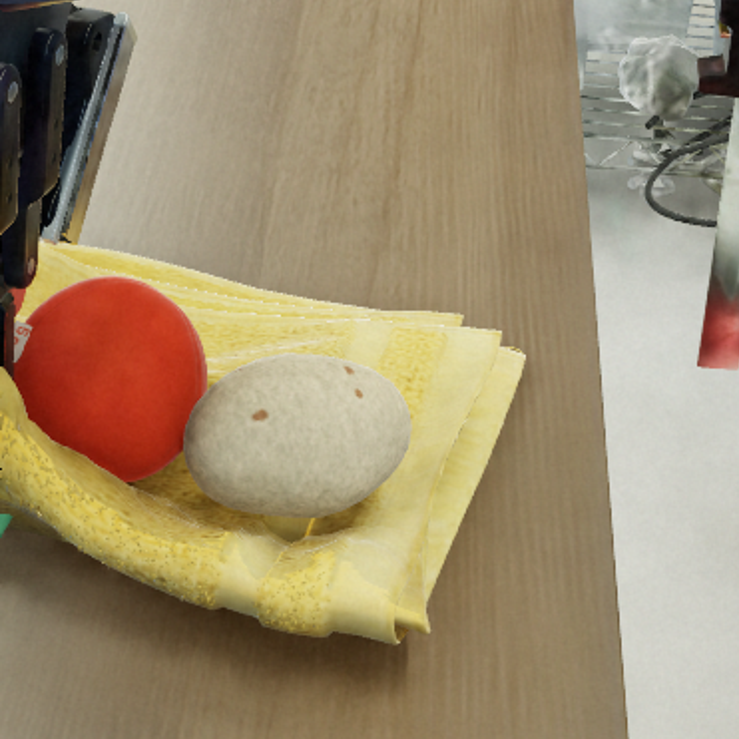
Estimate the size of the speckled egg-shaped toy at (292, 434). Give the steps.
Real size ~ 5.7 cm
Edges: (187, 423), (408, 448)
Size in pixels = sqrt((408 - 187)**2 + (448 - 423)**2) = 222 px
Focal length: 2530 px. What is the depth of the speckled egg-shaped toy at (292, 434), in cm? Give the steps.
Depth = focal length * real size / size in pixels = 2530 * 5.7 / 222 = 65.0 cm
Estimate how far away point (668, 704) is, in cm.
173.7
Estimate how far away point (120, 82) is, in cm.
64.0
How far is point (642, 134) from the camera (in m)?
2.505
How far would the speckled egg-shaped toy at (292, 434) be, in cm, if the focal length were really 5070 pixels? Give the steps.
Depth = focal length * real size / size in pixels = 5070 * 5.7 / 222 = 130.2 cm
